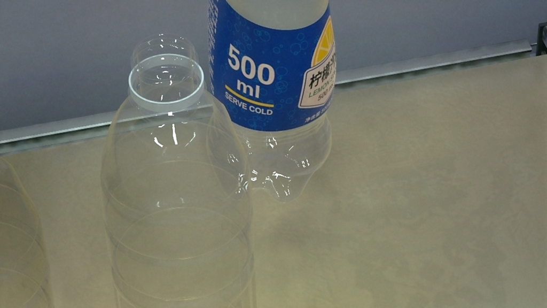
Which is closer to where the photo was taken from, the small clear bottle near x=174, y=192 or point x=481, y=98?
The small clear bottle near x=174, y=192 is nearer the lens.
How far back from the lens is point x=460, y=170? In centimeters, please.
It's roughly 104.7 cm from the lens.
Determine the distance from the small clear bottle near x=174, y=192 to point x=481, y=98. In centimeters, please.
roughly 31.2 cm
From this vantage point, how far off is point x=511, y=43? In centimeters, please.
Depth: 115.1 cm.
Tell me the distance from the viewpoint to point x=316, y=279. In centimeters, please.
The camera is 99.4 cm from point x=316, y=279.
